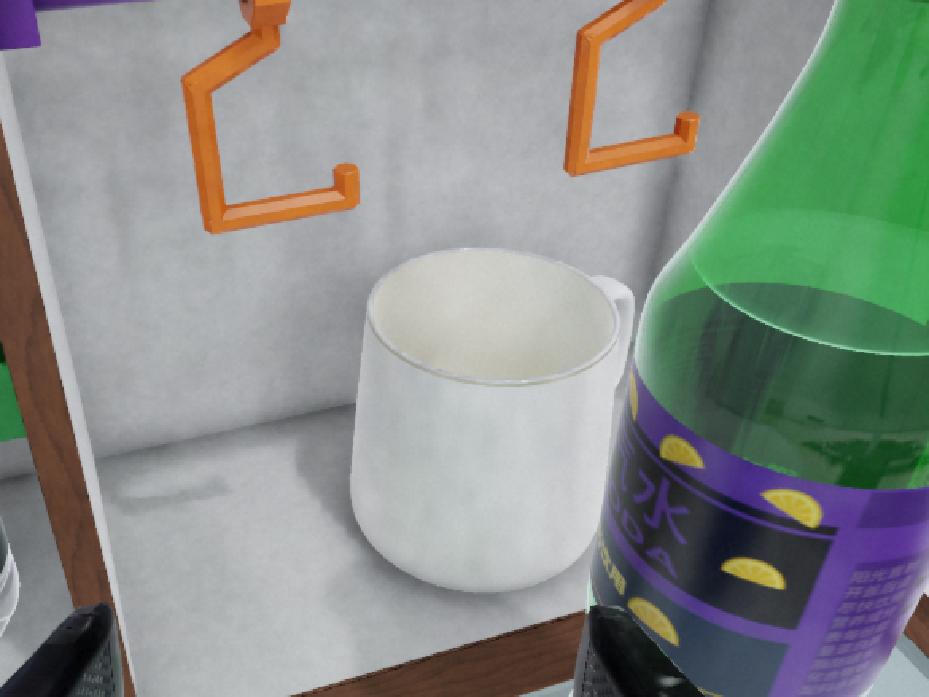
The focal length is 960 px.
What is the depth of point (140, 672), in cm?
30.7
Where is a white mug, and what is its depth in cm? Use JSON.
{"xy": [468, 444], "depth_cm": 29.4}
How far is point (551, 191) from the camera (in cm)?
38.9
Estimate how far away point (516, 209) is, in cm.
38.8
